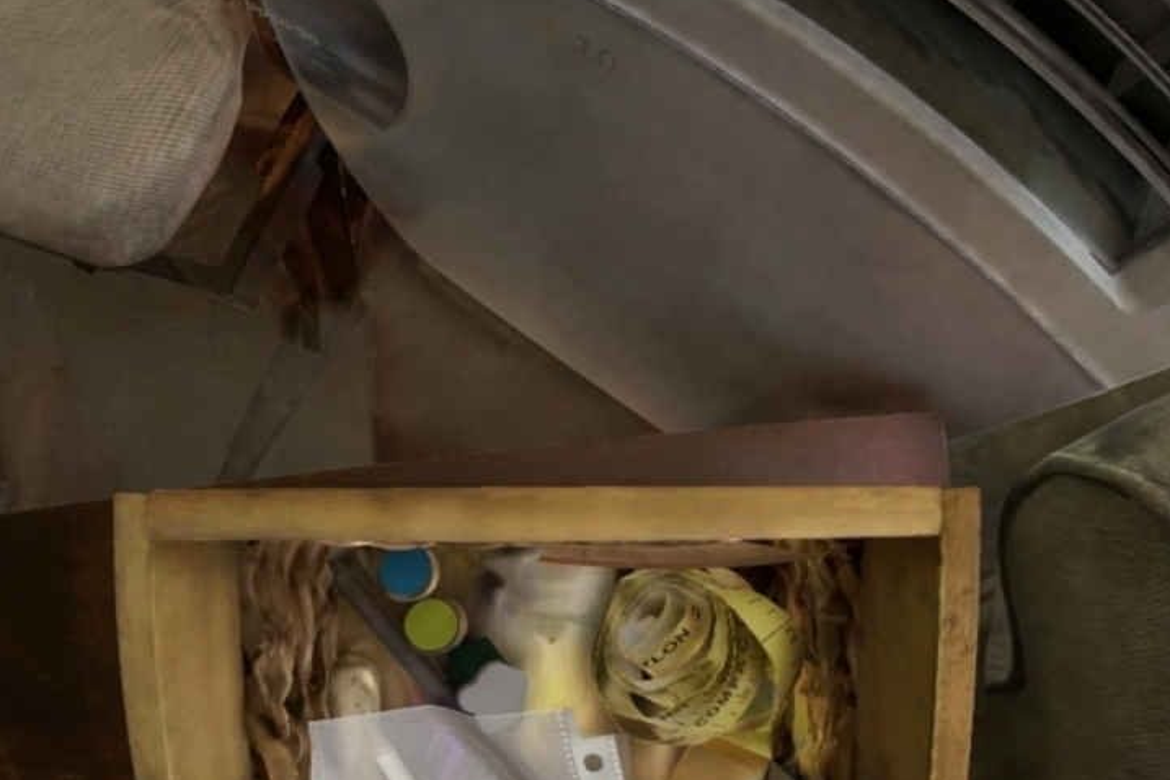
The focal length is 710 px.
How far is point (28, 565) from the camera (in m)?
0.217
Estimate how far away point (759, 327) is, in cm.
32.6
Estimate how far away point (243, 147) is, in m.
0.770
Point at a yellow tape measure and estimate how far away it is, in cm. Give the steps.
Pixel: (718, 645)
Opposite edges: (592, 656), (804, 656)
Span in the image = 804 − 592 = 212 px
Actual span ≈ 6.9 cm
Distance from the camera = focal length × actual span ÷ span in the image = 710 × 6.9 ÷ 212 = 23.1 cm
